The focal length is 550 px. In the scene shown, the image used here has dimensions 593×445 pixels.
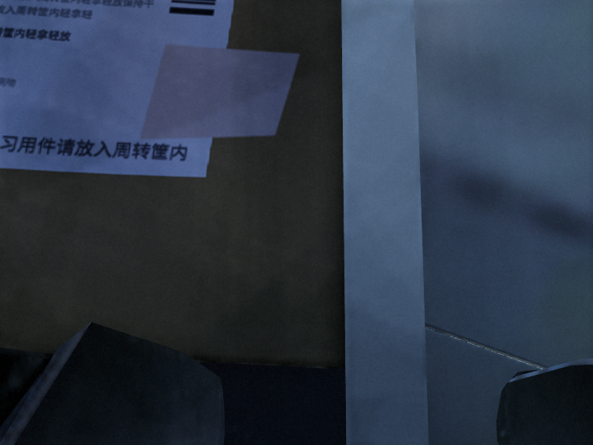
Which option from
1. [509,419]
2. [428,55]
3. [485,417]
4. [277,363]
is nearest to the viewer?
[509,419]

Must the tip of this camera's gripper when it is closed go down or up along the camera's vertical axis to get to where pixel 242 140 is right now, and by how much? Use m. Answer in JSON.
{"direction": "up", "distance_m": 0.039}

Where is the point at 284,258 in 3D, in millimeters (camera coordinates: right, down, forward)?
(-2, 7, 114)

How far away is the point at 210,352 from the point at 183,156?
0.042 m

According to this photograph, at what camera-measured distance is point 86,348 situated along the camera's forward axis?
32 mm

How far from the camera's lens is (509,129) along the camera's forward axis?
0.195 m

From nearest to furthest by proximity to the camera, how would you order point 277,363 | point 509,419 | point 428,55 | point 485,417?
point 509,419
point 277,363
point 485,417
point 428,55

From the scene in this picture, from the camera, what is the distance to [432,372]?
6.88 inches

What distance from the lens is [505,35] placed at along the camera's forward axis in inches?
8.03

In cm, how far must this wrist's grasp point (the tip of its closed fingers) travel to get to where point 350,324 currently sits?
0.9

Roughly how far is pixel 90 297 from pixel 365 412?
0.061 metres

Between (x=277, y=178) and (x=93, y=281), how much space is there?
4.4 cm

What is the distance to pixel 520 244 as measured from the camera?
0.185m

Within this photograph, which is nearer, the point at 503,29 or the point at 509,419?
the point at 509,419

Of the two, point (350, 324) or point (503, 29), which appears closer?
point (350, 324)

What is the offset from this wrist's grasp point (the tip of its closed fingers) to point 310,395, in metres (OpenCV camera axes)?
(-0.005, 0.032, 0.088)

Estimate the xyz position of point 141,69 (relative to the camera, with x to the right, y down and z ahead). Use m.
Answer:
(-0.035, -0.035, 0.124)

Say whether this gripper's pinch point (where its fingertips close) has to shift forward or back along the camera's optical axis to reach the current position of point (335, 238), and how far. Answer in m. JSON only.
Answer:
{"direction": "forward", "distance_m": 0.035}

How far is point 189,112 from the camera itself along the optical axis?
12.2 centimetres

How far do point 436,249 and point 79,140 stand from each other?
0.118 metres

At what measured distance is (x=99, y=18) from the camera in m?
0.126

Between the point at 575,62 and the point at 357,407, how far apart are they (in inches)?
6.82

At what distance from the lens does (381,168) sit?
0.095 m

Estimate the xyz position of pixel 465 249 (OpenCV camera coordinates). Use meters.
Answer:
(0.057, 0.009, 0.184)

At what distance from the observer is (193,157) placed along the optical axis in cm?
11.9

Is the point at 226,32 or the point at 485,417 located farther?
the point at 485,417

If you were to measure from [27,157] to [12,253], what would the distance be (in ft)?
0.069
